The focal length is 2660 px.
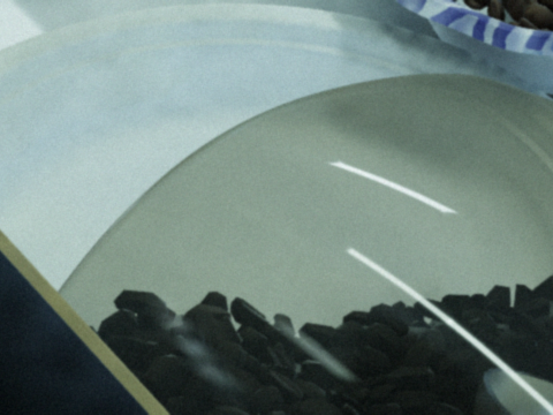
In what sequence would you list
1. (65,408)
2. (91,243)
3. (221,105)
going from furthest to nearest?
(221,105) → (91,243) → (65,408)

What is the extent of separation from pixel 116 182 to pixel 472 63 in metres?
0.116

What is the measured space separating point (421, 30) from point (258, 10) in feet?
0.212

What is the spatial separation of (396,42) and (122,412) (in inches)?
16.69

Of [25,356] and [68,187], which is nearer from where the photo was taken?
[25,356]

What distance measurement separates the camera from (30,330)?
1.401ft

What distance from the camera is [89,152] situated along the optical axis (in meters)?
0.806

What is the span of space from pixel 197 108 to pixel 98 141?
3.4 centimetres

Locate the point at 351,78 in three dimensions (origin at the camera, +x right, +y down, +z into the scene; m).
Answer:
(0.023, -0.040, 0.824)

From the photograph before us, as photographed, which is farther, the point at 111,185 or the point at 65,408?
the point at 111,185

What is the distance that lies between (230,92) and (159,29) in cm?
3.0

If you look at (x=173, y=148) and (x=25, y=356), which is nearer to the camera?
(x=25, y=356)

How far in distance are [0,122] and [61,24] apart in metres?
0.082

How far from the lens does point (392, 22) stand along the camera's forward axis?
0.873m

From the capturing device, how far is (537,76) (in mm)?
826

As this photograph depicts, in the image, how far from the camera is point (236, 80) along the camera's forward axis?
82.7 cm

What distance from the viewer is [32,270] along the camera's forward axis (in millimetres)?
442

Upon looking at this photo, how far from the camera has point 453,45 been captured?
82.7 centimetres

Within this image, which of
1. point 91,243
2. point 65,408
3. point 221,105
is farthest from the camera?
point 221,105

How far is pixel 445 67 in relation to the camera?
81.5 cm

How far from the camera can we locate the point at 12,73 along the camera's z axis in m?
0.801

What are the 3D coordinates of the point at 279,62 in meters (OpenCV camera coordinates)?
(0.001, -0.045, 0.827)

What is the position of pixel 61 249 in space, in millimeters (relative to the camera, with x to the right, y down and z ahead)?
(-62, 12, 767)
